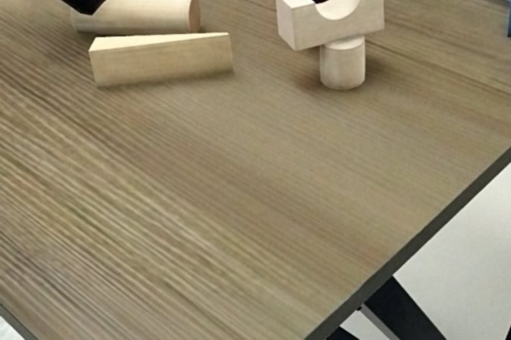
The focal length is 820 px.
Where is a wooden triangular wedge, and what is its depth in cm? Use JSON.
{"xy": [192, 57], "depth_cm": 53.8}
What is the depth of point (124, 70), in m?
0.54
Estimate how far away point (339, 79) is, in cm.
51.7
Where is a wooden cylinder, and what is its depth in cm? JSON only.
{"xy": [346, 71], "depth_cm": 51.4}
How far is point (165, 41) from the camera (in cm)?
52.9
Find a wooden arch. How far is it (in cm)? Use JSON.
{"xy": [298, 28], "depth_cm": 49.7}
